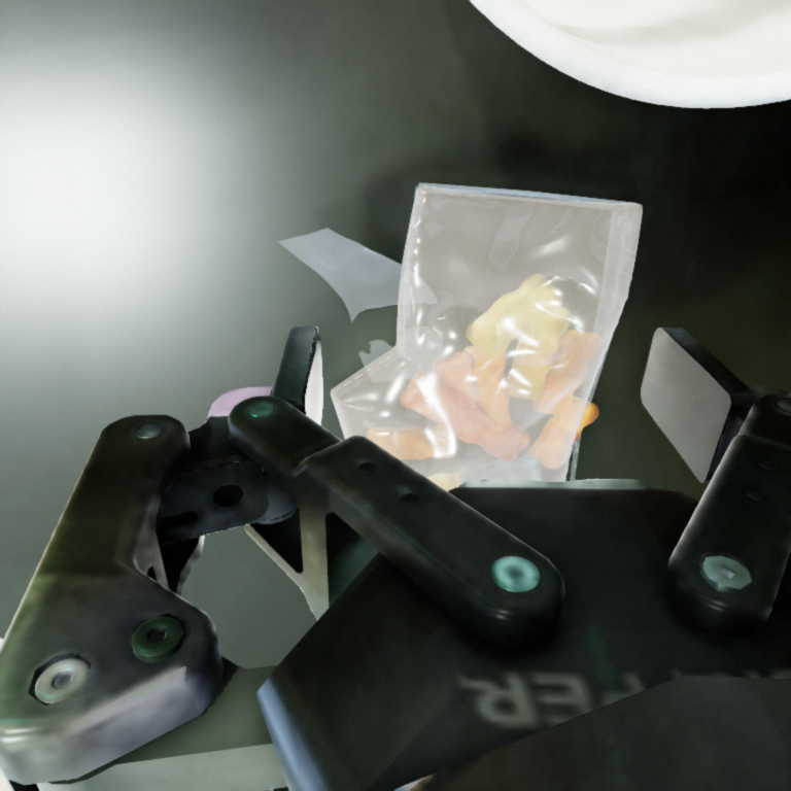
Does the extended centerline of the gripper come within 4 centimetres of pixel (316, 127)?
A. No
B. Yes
A
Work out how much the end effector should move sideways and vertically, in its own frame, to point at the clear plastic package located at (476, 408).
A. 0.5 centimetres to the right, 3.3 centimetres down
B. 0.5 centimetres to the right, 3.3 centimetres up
A
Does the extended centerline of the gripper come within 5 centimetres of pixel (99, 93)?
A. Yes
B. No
B
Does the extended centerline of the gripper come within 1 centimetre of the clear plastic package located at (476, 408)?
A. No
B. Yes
A
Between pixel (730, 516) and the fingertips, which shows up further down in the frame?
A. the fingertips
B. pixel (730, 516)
B
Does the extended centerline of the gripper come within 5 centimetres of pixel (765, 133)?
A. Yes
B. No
B
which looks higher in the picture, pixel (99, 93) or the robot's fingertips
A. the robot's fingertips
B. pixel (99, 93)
B
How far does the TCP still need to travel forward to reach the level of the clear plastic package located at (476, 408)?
1.8 centimetres
